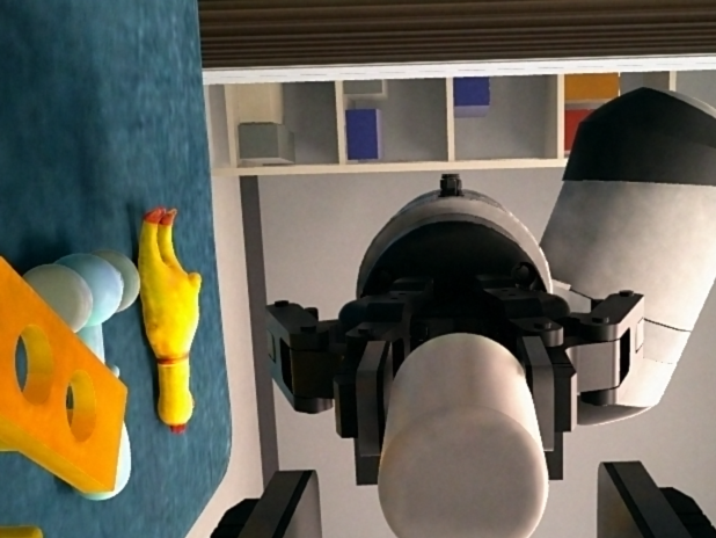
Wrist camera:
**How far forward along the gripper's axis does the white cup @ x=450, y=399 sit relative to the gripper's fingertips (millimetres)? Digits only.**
22

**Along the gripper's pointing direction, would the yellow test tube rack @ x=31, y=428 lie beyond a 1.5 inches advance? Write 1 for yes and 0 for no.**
1

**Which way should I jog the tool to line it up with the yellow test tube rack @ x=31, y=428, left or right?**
left

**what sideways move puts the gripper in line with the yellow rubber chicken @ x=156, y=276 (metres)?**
left: 0.187

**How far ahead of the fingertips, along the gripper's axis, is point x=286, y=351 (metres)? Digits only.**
0.126

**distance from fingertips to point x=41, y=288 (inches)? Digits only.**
11.9

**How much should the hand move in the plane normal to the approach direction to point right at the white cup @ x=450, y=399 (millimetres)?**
left: 2, then up: 16

